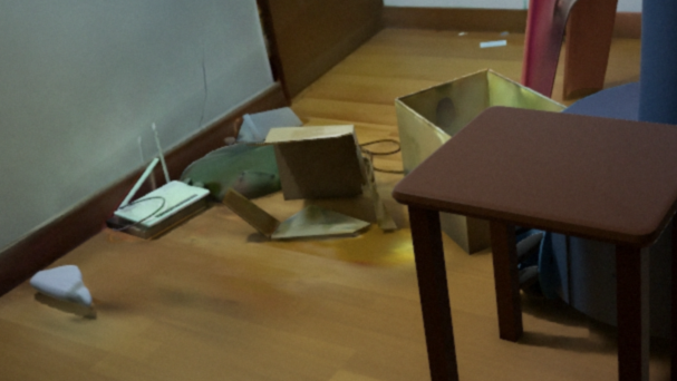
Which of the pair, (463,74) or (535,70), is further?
(463,74)

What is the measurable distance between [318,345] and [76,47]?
91.2 cm

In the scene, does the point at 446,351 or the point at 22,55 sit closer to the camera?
the point at 446,351

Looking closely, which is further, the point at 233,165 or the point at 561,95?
the point at 561,95

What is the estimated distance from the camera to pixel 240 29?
2474mm

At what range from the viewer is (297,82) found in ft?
9.030

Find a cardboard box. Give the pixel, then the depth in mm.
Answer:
(310, 152), 2073 mm

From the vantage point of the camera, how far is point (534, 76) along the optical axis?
1993 mm

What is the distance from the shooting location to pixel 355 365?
155.0 cm

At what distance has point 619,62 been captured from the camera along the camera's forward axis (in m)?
2.567

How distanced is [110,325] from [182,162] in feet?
2.136

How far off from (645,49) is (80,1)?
122.9cm

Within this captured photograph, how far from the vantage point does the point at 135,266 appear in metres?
1.972

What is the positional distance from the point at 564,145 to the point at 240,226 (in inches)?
38.74

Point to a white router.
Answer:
[162, 215]

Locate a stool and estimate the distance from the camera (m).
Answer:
[528, 188], 1.154 m

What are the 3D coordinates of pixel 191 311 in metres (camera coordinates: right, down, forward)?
(-0.287, 0.236, 1.781)

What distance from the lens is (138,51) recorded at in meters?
2.187

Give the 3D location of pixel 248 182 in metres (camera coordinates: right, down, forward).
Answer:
(-0.213, -0.020, 2.147)

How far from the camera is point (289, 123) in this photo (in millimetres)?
2520
